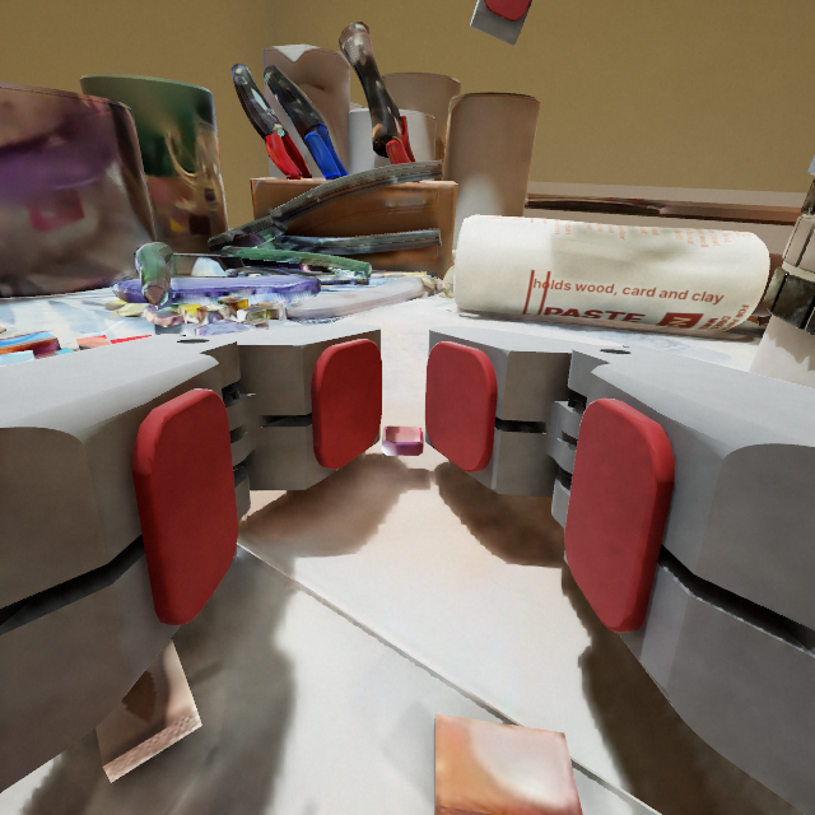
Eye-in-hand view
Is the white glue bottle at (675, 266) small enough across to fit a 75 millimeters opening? yes
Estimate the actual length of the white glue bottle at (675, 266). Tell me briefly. Taking its longest dimension, the white glue bottle at (675, 266) measures about 184 millimeters.
